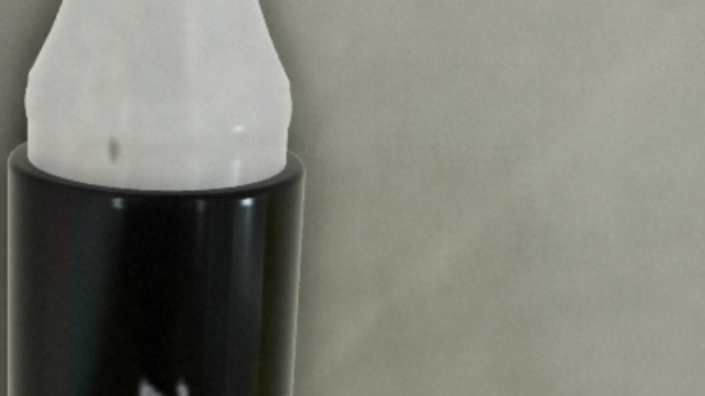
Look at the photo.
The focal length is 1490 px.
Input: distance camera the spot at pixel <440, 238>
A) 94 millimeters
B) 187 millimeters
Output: A) 94 millimeters
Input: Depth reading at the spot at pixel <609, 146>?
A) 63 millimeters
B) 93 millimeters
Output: B) 93 millimeters
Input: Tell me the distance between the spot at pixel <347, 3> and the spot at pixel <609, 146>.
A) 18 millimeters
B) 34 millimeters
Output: A) 18 millimeters
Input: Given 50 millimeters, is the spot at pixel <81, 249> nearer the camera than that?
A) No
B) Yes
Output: A) No
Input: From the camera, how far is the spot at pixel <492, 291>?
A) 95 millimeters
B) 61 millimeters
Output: A) 95 millimeters
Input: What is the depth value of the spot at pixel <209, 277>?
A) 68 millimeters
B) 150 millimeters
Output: A) 68 millimeters
